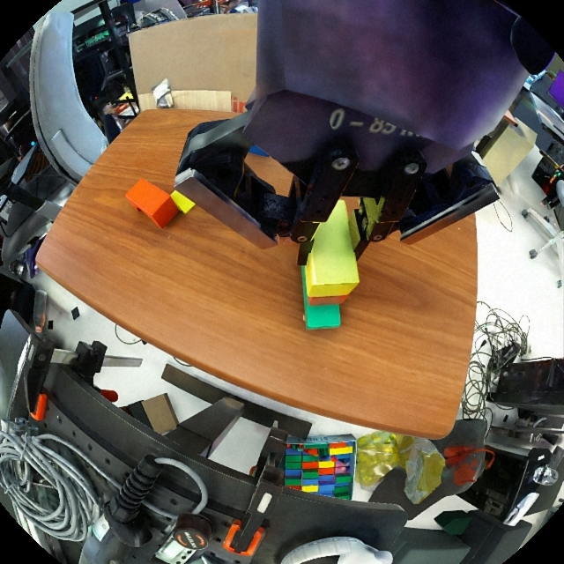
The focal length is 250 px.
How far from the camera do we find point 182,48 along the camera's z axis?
0.25m

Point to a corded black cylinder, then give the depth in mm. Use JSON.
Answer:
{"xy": [134, 487], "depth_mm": 126}

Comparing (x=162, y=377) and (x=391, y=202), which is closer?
(x=391, y=202)

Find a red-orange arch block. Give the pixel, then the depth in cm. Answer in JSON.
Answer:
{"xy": [146, 195], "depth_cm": 23.0}

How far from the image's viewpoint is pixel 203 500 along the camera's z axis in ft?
0.47

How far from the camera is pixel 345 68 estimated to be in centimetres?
3.1

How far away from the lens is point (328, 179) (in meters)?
0.07

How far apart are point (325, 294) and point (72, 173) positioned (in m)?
0.80

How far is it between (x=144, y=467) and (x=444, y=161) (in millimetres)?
265

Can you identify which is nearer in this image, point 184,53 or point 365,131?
point 365,131

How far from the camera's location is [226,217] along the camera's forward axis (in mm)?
93

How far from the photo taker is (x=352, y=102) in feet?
0.12

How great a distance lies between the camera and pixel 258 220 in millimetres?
104

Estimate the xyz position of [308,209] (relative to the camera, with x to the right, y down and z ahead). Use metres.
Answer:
(0.010, -0.028, 0.091)

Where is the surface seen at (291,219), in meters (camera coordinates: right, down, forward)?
(0.004, -0.030, 0.116)

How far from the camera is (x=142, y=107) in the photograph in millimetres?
355

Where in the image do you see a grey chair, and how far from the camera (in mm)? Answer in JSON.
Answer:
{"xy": [70, 129], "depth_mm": 426}

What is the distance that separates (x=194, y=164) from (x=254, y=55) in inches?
13.32

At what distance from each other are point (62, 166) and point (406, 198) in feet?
2.69

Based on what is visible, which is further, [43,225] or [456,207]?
[43,225]
